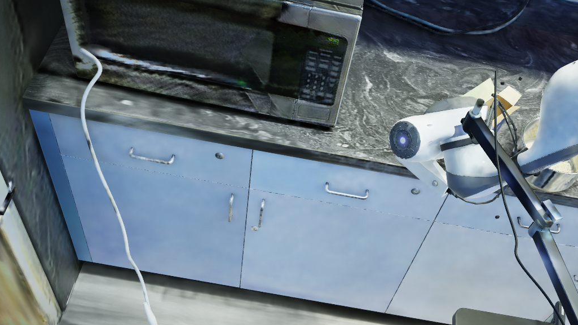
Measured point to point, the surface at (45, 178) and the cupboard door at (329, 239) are 2.5 feet apart.
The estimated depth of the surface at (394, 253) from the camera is 5.9 feet.
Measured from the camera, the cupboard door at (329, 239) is 5.8 feet away.
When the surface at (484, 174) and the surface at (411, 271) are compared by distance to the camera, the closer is the surface at (484, 174).
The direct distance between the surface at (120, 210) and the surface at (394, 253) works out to 2.6 feet.
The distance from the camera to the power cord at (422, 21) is 5.8 feet.
